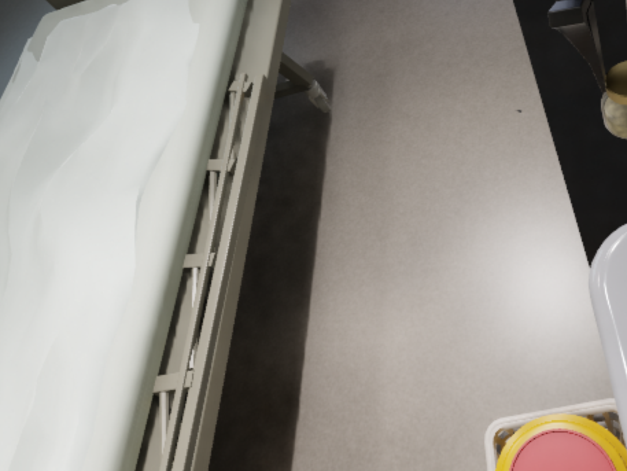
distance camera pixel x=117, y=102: The camera's distance to pixel x=117, y=102 comes out to 1.60 m.
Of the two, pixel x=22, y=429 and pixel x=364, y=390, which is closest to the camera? Between pixel x=364, y=390 and pixel x=22, y=429, the nearer to the camera turns out to be pixel x=22, y=429.
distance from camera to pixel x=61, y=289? Pixel x=61, y=289 is at a depth of 1.33 m.
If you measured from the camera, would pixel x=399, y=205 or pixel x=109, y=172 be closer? Comparing how far pixel x=399, y=205 and pixel x=109, y=172 are from the camera, the nearer is pixel x=109, y=172.
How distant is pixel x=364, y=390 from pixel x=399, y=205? In the real scene, pixel x=399, y=205 and pixel x=364, y=390 are separated by 0.52 m, point to point.
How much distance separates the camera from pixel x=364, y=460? The z-distance from the camera to pixel x=364, y=460 is 1.48 m.
